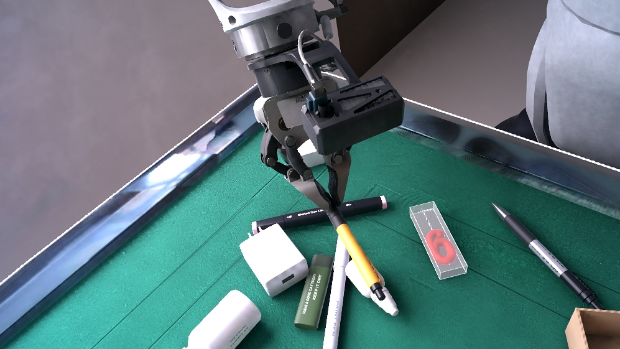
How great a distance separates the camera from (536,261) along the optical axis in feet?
1.598

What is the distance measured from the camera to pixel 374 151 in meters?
0.631

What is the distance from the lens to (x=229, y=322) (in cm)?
44.7

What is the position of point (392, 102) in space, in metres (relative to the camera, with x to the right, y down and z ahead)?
(0.056, -0.049, 0.338)

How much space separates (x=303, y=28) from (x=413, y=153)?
10.82 inches

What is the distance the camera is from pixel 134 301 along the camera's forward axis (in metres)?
0.522

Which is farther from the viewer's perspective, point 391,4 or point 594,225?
point 391,4

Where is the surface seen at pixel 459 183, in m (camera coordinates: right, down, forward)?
(0.174, 0.010, 0.573)

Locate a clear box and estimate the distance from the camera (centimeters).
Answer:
[427, 229], 51.7 centimeters

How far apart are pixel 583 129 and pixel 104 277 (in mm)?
569

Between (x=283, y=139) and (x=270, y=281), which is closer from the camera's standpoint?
(x=283, y=139)

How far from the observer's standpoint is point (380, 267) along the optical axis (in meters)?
0.508

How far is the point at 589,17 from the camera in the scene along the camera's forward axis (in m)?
0.484

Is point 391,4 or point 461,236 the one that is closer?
point 461,236

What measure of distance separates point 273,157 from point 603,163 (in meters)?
0.414

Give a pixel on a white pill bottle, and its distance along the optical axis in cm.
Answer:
[229, 330], 44.5 cm

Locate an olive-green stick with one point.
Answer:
(310, 307)

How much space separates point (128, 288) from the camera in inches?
21.05

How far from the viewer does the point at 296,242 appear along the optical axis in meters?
0.546

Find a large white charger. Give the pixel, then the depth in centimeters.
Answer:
(278, 253), 50.1 centimeters

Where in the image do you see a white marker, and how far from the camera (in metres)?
[342, 254], 0.509 metres

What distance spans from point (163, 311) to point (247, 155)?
237 mm
